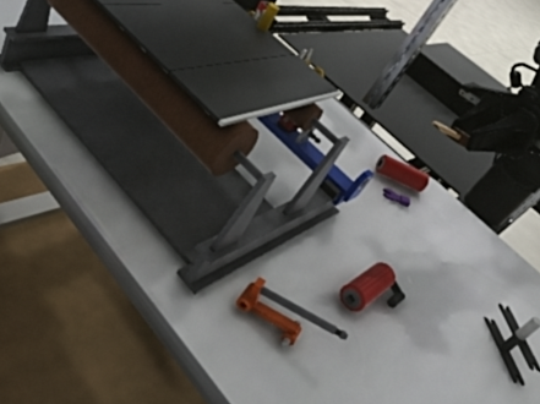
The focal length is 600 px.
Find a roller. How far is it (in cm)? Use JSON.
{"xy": [394, 173], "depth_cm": 88.1}
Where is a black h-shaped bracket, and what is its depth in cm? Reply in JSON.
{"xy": [523, 331], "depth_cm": 67.5}
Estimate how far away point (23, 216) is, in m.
1.490
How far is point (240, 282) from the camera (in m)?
0.596
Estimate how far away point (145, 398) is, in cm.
129.2
